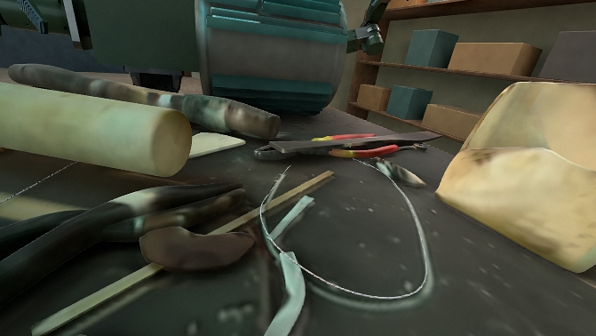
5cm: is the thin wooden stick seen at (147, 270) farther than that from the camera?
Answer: Yes.
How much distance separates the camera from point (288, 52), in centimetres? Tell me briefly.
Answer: Depth: 31.4cm.
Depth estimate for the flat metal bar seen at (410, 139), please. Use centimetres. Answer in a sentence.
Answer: The flat metal bar seen at (410, 139) sits about 34.7cm away.
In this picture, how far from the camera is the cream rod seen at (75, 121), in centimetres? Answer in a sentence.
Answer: It's about 13.9cm away.
